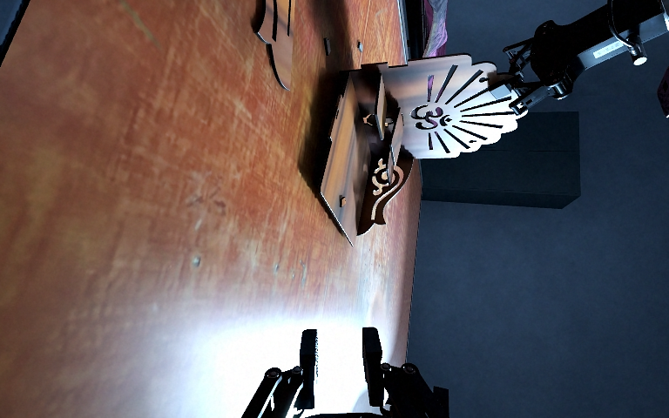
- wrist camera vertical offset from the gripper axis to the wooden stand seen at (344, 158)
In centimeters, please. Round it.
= up by 6
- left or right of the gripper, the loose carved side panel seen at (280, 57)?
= left
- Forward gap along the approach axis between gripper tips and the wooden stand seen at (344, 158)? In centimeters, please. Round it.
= 26
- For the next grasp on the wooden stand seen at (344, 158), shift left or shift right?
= right
